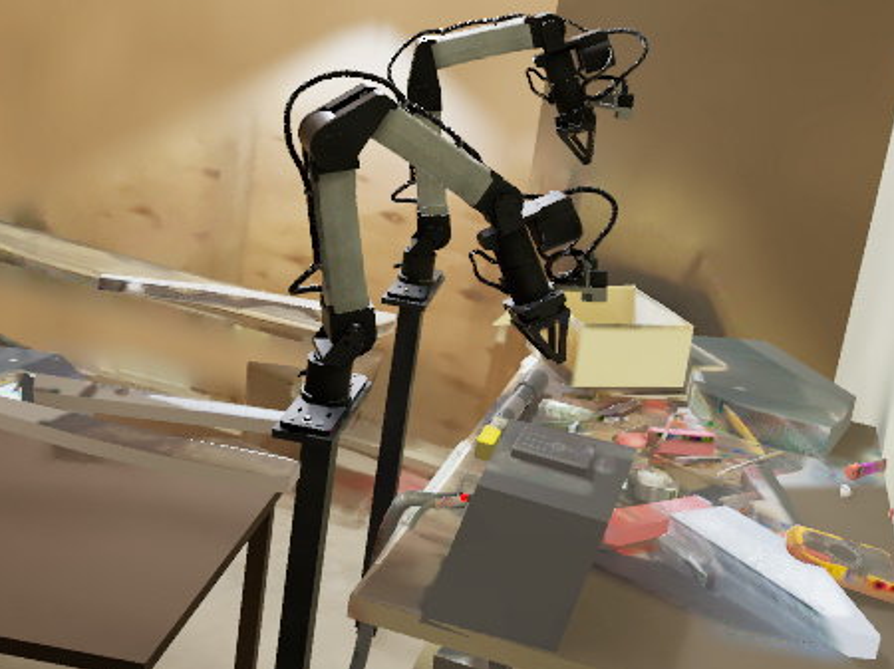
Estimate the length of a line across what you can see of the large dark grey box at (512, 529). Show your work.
Physical size: about 13.7 cm
Edge pixels: (465, 515), (595, 556)
Size in the image = sqrt((595 - 465)^2 + (556 - 515)^2) = 136 px
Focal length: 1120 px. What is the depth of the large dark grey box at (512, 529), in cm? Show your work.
Distance = focal length * physical size / size in the image = 1120 * 13.7 / 136 = 112.8 cm
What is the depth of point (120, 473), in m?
1.89
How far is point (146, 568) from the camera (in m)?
1.63
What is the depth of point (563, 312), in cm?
156.2
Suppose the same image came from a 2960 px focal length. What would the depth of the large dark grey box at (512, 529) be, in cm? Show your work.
Distance = focal length * physical size / size in the image = 2960 * 13.7 / 136 = 298.2 cm
